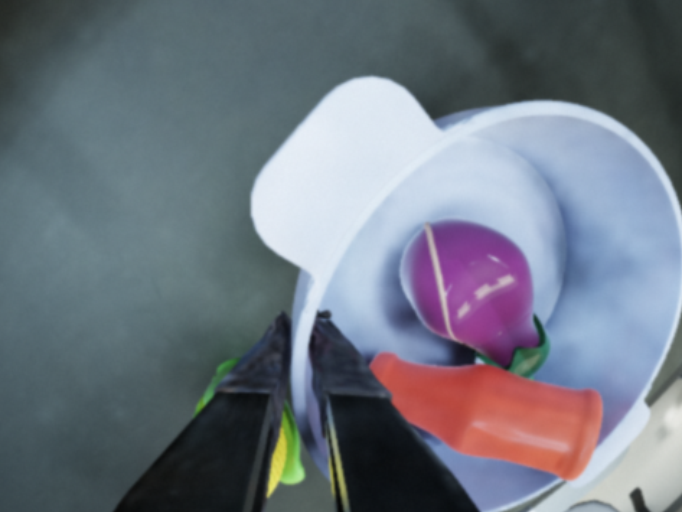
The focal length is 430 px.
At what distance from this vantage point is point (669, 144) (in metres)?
0.218

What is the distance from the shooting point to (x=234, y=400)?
3.03 inches

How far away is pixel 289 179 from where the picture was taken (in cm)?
7.6

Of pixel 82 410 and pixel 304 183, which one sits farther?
pixel 82 410

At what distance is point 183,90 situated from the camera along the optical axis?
0.162 m

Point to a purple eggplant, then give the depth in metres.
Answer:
(488,312), 0.116 metres

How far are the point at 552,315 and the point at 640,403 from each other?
52mm

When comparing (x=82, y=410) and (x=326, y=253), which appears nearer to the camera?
(x=326, y=253)

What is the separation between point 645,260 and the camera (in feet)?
0.383

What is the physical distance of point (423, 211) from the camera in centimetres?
13.6

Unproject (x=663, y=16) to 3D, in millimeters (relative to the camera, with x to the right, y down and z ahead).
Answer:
(206, -145, 189)

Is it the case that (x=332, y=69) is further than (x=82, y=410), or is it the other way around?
(x=82, y=410)

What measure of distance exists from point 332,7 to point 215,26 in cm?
5.0

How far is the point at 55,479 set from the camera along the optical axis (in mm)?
215

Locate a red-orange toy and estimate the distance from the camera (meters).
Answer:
(421, 394), 0.126 meters

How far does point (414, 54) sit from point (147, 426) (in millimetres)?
234

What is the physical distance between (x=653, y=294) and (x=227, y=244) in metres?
0.169

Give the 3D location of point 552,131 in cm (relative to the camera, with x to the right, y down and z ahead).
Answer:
(6.0, -3.4, 10.8)

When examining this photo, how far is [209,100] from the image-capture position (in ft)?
0.542
